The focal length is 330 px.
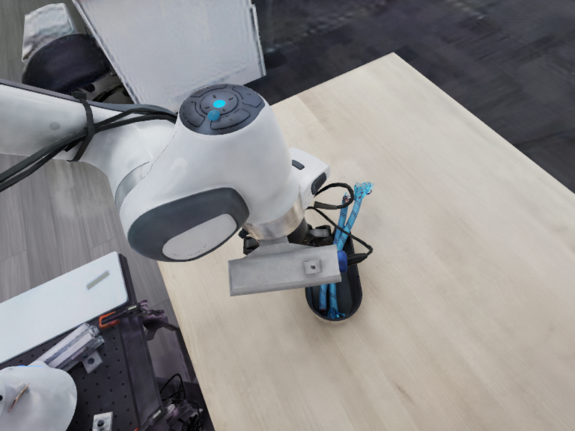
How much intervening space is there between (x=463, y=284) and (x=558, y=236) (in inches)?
8.68

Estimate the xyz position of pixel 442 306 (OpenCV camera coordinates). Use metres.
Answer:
(0.277, 0.162, 0.581)

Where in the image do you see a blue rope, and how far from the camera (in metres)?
(360,195), 0.622 metres

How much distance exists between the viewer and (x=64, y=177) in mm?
1977

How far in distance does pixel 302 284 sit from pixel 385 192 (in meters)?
0.417

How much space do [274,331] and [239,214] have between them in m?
0.351

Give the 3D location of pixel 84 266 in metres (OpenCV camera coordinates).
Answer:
(-0.515, 0.130, 0.828)

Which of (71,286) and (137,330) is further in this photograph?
(71,286)

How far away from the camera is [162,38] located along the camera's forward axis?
5.595ft

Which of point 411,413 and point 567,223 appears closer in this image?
point 411,413

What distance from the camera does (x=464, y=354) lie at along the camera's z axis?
21.25 inches

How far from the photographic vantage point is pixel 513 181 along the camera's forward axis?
69.9 centimetres

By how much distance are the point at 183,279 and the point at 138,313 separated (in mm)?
182

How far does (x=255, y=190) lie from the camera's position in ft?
0.992

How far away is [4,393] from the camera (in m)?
0.500

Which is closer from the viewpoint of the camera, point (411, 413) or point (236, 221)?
point (236, 221)

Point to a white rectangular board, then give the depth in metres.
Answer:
[99, 288], 0.793 metres

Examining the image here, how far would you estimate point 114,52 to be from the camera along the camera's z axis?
1.644 meters

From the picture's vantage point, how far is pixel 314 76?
88.49 inches
